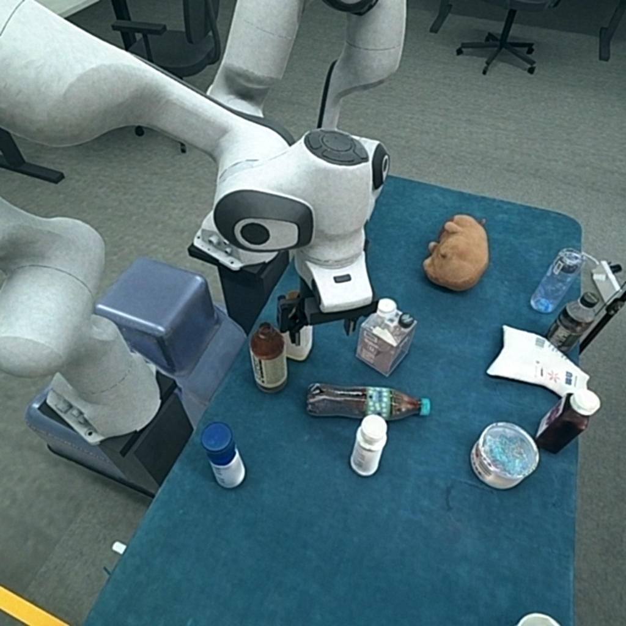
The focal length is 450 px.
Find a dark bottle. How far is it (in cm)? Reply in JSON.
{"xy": [576, 322], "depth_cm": 91.3}
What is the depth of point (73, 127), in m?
0.408
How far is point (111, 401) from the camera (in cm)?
78.9
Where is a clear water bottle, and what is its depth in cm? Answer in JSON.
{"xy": [544, 294], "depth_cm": 103.6}
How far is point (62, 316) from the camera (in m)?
0.580
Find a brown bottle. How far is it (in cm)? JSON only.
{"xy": [266, 375], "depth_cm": 87.9}
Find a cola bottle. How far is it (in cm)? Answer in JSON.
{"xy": [345, 396], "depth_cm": 87.1}
